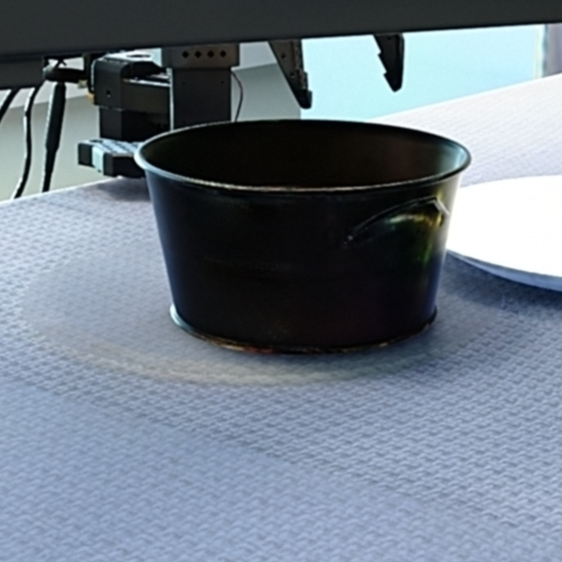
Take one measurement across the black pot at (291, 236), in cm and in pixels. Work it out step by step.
Actual span: about 14.4 cm
Edge pixels: (158, 236), (449, 236)
Span in pixels = 449 - 158 = 291 px
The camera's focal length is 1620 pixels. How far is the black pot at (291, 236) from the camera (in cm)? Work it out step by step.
Depth = focal length * actual span / span in pixels = 1620 * 14.4 / 291 = 80.2 cm
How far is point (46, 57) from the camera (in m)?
1.079
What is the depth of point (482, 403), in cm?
73.3
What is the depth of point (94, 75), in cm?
110.1
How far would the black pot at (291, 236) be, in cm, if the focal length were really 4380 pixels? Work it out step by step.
Depth = focal length * actual span / span in pixels = 4380 * 14.4 / 291 = 216.7 cm
